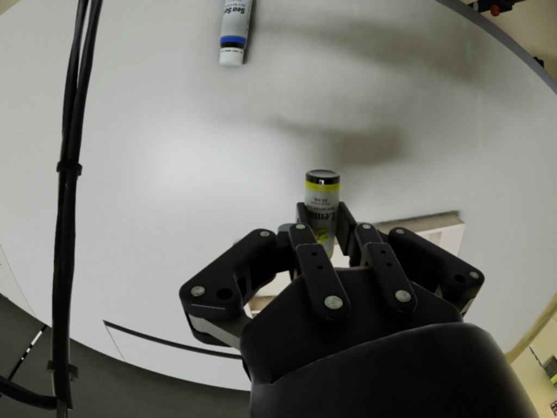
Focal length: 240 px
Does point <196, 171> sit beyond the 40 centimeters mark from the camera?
No.
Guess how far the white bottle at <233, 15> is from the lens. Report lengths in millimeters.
154 millimeters.
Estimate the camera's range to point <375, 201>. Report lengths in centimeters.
24.8 centimeters.
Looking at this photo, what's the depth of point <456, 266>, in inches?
3.5 inches.
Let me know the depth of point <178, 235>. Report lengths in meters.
0.267 meters.
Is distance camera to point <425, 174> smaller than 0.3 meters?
Yes.
